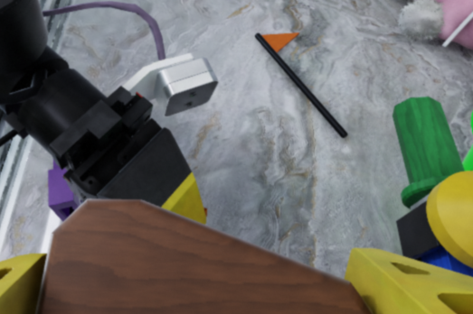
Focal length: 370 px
Question: How far does the camera sit from the green handle?
Answer: 6.5 inches.

Question: Project the fingertip-to-flag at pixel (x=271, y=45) vector onto the approach axis: how long is it?
Answer: 16.9 inches.

Question: Estimate how far the flag sits to the left or right of the gripper tips.
Answer: 4.0 inches to the right.

Question: For alignment with the green handle, is a rightward move of the end effector required? Write 1 for yes and 0 for no.
Answer: 1

